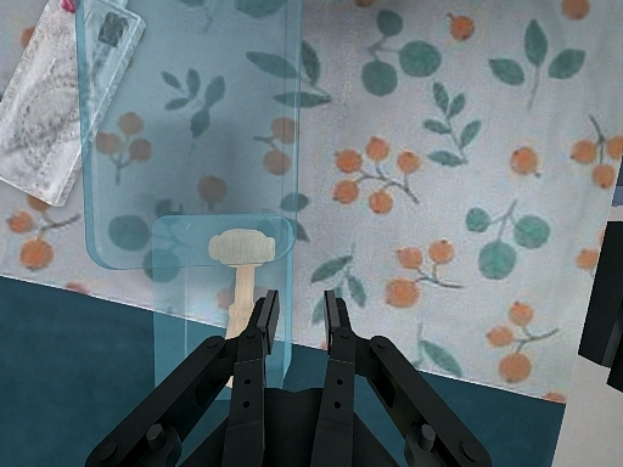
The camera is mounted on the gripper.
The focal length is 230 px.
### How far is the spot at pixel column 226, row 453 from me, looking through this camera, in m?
0.072

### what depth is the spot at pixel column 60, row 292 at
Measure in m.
0.212

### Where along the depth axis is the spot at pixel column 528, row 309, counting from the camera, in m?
0.212

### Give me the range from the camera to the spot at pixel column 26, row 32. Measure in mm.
203

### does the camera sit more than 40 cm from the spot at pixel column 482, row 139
no

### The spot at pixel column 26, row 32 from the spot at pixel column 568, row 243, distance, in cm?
51.4

